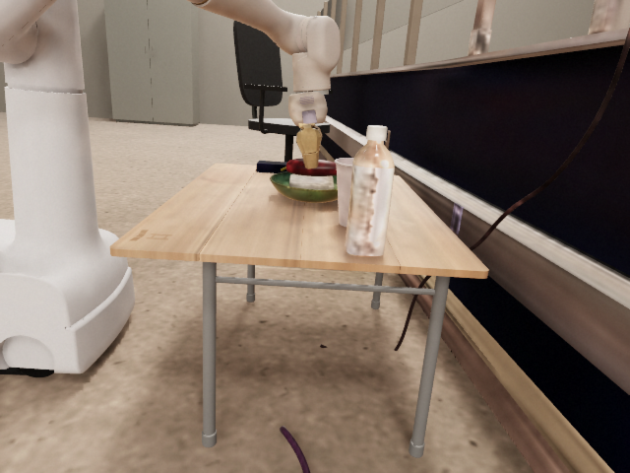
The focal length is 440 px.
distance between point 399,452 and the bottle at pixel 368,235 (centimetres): 51.1
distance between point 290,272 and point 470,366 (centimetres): 78.6
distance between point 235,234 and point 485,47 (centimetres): 102.9
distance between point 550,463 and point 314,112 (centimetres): 88.2
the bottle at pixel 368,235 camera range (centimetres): 70.5
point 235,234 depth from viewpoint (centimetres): 79.2
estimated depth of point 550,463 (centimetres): 91.7
